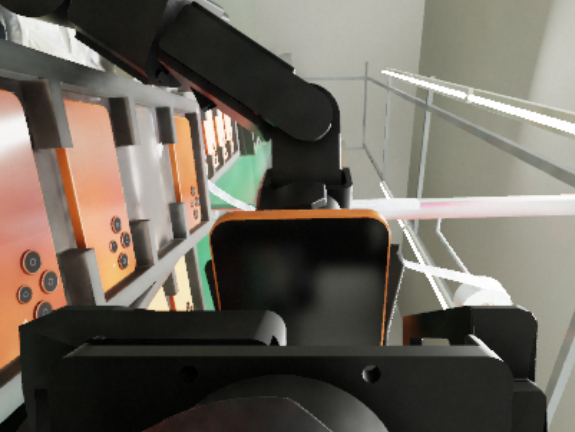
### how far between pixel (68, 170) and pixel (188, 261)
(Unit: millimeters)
Around 467 millimeters

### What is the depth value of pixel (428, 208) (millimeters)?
Around 1017 millimeters

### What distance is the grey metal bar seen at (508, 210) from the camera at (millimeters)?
Around 1000 millimeters

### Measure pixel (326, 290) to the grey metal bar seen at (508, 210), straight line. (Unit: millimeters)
Around 1040 millimeters

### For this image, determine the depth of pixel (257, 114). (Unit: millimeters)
Around 301 millimeters

